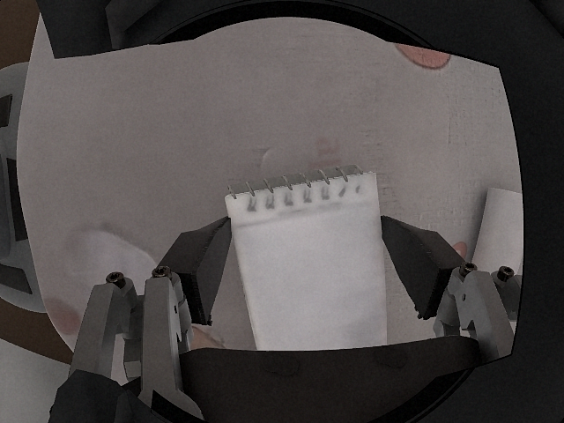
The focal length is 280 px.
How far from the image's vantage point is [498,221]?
16.6 centimetres

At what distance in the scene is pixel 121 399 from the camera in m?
0.011

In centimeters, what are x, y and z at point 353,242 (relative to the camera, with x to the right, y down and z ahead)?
(3.4, 1.5, 12.8)

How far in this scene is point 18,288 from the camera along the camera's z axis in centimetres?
37.9

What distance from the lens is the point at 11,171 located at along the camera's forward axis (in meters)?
0.327

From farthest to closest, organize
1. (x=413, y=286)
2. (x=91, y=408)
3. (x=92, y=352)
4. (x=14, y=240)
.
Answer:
1. (x=14, y=240)
2. (x=413, y=286)
3. (x=92, y=352)
4. (x=91, y=408)

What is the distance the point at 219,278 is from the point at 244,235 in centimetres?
2.9

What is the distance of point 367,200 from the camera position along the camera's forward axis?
12.4 centimetres

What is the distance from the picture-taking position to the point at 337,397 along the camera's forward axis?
1.46 inches

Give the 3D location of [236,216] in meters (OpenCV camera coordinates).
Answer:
(-0.021, 0.002, 0.125)

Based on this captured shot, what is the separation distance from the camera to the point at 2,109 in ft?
0.990

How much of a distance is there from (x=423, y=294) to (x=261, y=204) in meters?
0.077

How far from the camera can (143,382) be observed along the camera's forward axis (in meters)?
0.032

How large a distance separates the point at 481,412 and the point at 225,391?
3.8 centimetres

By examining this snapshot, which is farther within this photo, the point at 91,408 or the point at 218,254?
the point at 218,254

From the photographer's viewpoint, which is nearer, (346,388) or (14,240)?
(346,388)

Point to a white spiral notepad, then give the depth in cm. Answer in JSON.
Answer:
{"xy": [289, 219], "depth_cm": 12.6}
